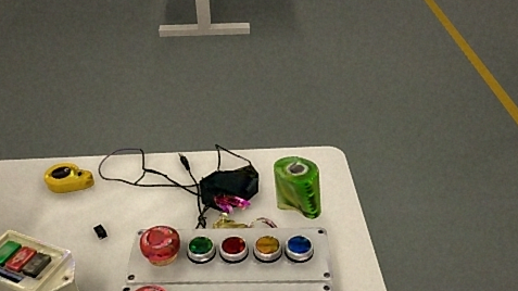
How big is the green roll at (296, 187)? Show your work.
Real size: about 7.2 cm
Opposite edges: (295, 156), (298, 211)
Apparent size = sqrt((298 - 295)^2 + (211 - 156)^2) = 55 px
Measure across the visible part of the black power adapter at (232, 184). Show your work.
Real size: about 6.8 cm
Opposite edges: (209, 174), (255, 194)
Apparent size = sqrt((255 - 209)^2 + (194 - 174)^2) = 50 px
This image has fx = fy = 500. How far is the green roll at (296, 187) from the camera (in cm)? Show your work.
Depth = focal length * real size / apparent size = 500 * 7.2 / 55 = 65.5 cm
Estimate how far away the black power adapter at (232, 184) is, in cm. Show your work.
Depth = focal length * real size / apparent size = 500 * 6.8 / 50 = 68.0 cm
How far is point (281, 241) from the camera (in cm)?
52.4
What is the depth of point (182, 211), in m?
0.650
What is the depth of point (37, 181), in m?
0.693
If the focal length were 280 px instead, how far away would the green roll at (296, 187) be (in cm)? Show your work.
Depth = focal length * real size / apparent size = 280 * 7.2 / 55 = 36.7 cm
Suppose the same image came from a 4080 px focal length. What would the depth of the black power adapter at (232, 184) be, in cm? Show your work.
Depth = focal length * real size / apparent size = 4080 * 6.8 / 50 = 554.9 cm
